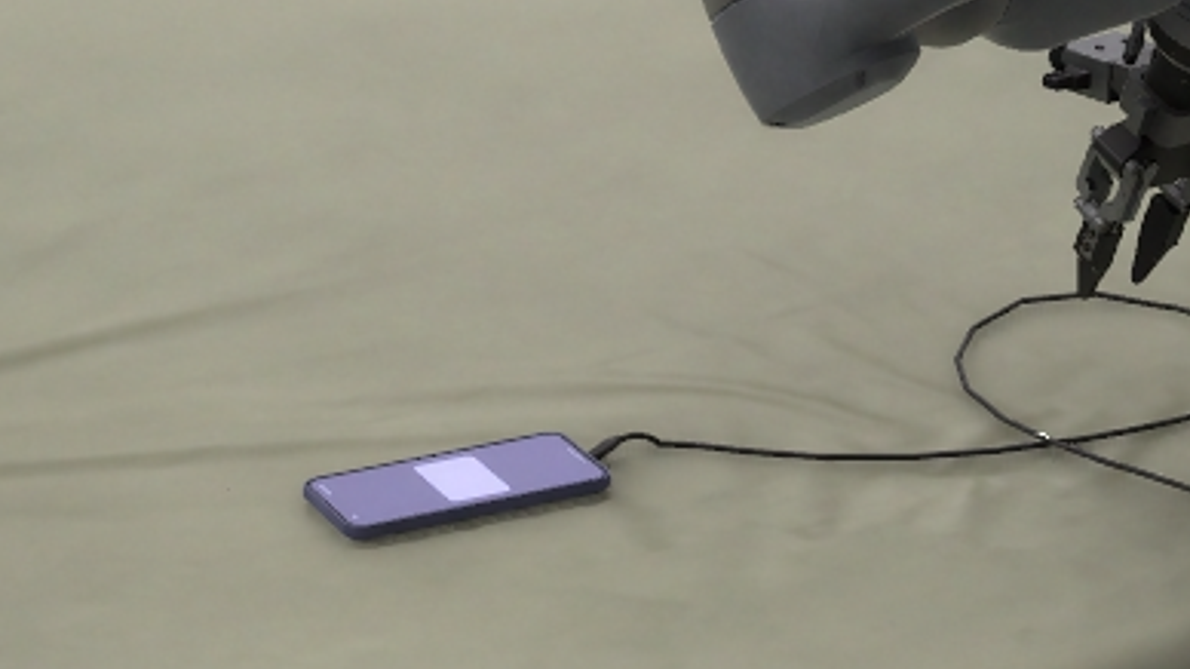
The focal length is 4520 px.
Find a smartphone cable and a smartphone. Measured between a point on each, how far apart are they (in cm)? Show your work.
Smartphone cable: at (1068, 443), depth ≈ 270.2 cm
Smartphone: at (516, 486), depth ≈ 262.5 cm
Difference in the image plane ≈ 32.6 cm
Depth difference = 270.2 - 262.5 = 7.7 cm
Total distance = √(difference in the image plane² + depth difference²) = √(32.6² + 7.7²) = 33.5 cm
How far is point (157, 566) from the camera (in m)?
2.548
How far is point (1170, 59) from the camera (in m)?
2.510
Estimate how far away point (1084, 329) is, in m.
2.882
